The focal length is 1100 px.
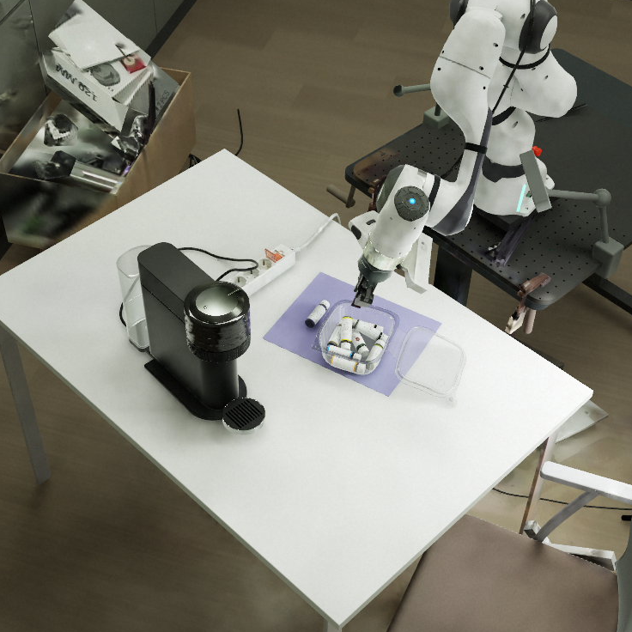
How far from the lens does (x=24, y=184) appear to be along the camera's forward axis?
3275 millimetres

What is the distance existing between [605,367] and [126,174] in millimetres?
1601

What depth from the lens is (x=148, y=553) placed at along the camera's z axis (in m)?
2.941

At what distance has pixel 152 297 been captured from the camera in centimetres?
226.2

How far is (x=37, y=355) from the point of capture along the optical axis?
2450 millimetres

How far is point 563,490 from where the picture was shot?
10.208ft

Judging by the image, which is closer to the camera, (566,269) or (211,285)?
(211,285)

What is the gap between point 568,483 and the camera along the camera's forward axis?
7.654 ft

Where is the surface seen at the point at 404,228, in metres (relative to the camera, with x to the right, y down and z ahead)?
(0.167, -0.164, 2.070)

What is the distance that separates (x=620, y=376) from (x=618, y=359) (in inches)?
2.86

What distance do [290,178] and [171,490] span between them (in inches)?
56.81

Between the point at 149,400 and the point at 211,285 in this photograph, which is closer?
the point at 211,285

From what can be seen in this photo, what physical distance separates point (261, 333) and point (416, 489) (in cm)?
53.6

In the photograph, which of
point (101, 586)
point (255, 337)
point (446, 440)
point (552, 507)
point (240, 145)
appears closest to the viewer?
point (446, 440)

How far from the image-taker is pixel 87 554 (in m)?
2.936

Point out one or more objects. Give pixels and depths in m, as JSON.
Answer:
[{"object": "black coffee machine", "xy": [201, 310], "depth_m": 2.109}, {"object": "white box", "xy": [78, 39], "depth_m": 3.492}]

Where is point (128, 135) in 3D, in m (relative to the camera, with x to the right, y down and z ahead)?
(-0.595, -0.573, 3.483)

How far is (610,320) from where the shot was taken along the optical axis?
11.773 feet
